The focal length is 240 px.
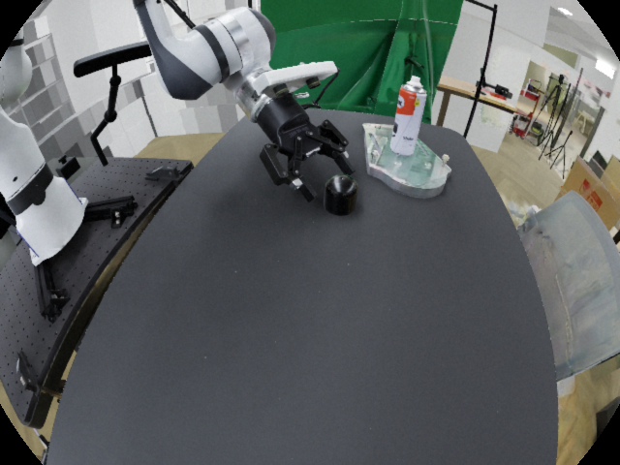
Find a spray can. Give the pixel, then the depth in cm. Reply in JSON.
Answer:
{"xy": [413, 98], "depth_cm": 36.8}

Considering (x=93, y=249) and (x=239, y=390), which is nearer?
(x=239, y=390)

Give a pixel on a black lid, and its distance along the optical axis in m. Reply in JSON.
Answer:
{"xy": [335, 200], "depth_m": 0.360}

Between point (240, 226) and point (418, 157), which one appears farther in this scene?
point (418, 157)

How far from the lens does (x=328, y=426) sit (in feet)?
0.62

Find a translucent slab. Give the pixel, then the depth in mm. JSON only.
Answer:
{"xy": [387, 167], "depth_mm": 439}

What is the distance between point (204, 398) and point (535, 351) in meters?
0.43

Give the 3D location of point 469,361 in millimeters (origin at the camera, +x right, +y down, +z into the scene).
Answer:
(190, 154, 219)

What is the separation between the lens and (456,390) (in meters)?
0.20

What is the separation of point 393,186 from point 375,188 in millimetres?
34

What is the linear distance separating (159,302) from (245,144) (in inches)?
16.14

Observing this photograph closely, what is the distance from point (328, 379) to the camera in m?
0.22

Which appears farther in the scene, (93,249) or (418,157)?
(418,157)

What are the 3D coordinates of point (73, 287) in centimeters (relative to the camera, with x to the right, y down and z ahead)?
(-41.2, 9.5, 27.4)

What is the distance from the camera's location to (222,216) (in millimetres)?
384

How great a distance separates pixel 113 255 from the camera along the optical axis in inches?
13.26

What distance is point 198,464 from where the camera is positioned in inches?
5.91

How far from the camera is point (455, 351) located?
23.1 cm

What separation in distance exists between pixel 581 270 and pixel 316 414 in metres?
0.64

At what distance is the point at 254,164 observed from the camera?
1.594 feet
